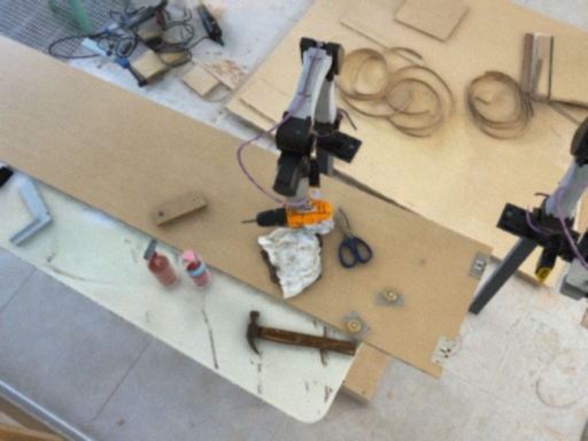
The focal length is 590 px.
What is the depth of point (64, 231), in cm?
170.0
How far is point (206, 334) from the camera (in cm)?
155.4
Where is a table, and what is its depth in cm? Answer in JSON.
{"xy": [69, 250], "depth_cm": 167.3}
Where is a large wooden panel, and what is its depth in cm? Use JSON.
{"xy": [89, 140], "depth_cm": 180.7}
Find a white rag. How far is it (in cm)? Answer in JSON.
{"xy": [300, 261], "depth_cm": 159.0}
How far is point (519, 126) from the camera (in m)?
2.591
